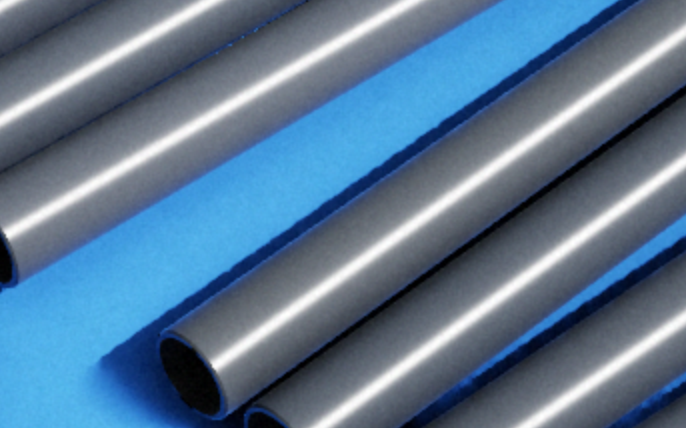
From where this photo was taken, how far away is the tube at [511, 161]? Roughly is fine.
=> Estimated at 29 inches.
I'd like the distance from the camera to pixel [351, 223]. Roughly is fine.
=> It's roughly 28 inches from the lens.
the camera and pixel [685, 135] more than 40 inches apart?
=> no
Work out how far pixel [681, 115] is from the camera's viewpoint. Roughly is fine.
=> It's roughly 30 inches from the lens.
